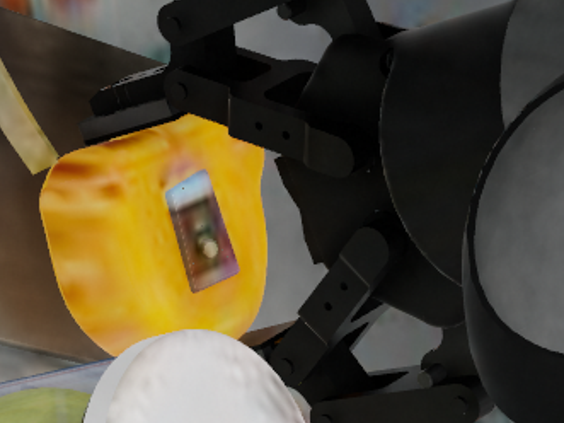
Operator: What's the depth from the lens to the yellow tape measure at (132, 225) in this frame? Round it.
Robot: 1.3 m.
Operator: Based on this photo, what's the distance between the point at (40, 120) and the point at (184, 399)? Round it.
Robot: 0.2 m.
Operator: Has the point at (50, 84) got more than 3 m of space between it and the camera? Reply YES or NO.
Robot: NO.
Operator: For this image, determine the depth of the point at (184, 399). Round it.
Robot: 1.1 m.
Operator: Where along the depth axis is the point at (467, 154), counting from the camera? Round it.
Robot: 1.2 m.
